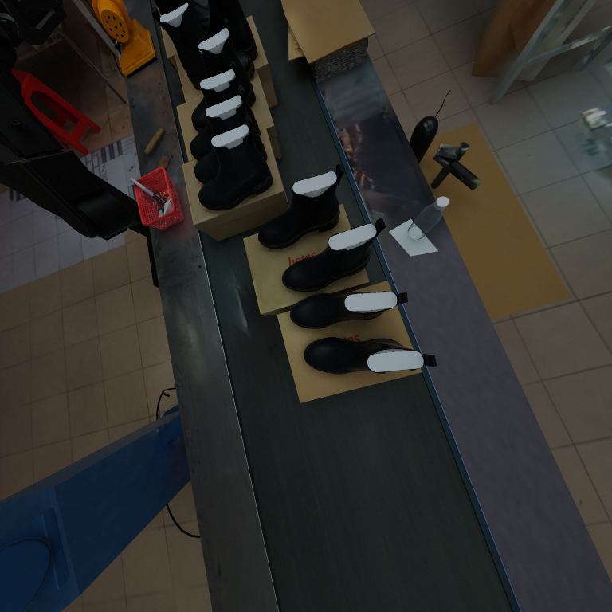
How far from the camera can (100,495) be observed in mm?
770

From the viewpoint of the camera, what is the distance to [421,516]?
0.54 metres

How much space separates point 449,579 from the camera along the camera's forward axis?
20.05 inches

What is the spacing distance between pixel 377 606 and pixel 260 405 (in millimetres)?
645

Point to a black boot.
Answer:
(239, 185)

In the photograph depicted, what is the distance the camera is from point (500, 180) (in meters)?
0.79

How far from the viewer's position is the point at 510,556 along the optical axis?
1.598 feet

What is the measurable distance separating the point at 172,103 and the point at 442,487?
1.86m

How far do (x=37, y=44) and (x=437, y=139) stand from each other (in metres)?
1.25

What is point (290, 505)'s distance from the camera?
0.59 metres

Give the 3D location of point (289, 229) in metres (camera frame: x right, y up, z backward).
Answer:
(-0.046, 0.212, -0.507)

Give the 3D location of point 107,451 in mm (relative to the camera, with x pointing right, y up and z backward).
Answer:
(-1029, -753, -941)

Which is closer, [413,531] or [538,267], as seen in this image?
[413,531]

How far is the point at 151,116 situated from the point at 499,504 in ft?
6.47

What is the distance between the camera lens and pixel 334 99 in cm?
73.7

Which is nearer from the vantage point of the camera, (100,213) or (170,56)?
(100,213)

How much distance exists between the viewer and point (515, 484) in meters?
0.50

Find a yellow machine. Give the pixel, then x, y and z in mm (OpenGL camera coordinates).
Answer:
(136, 37), at (-791, 1257, -850)

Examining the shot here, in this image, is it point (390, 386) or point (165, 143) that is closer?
point (390, 386)
